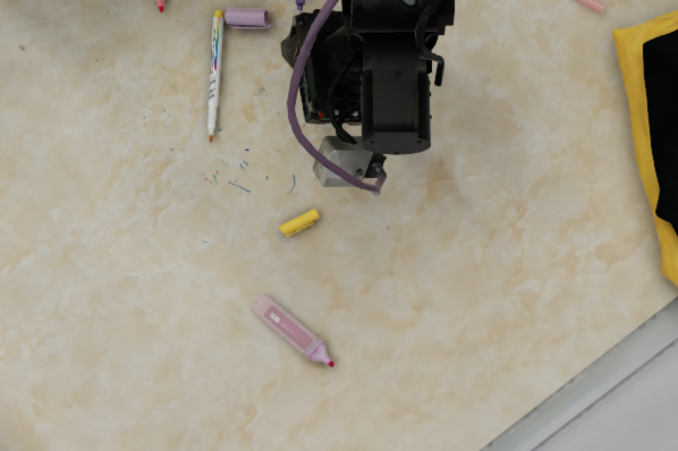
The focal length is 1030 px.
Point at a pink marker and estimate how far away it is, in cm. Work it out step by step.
Pixel: (279, 313)
Edge pixels: (257, 301), (333, 365)
Apparent span = √((333 − 257)² + (365 − 301)²) = 99 px
Actual span ≈ 10.1 cm
Distance = focal length × actual span ÷ apparent span = 1030 × 10.1 ÷ 99 = 105.1 cm
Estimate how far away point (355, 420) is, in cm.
107.2
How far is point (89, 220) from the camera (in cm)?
105.7
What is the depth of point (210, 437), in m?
1.06
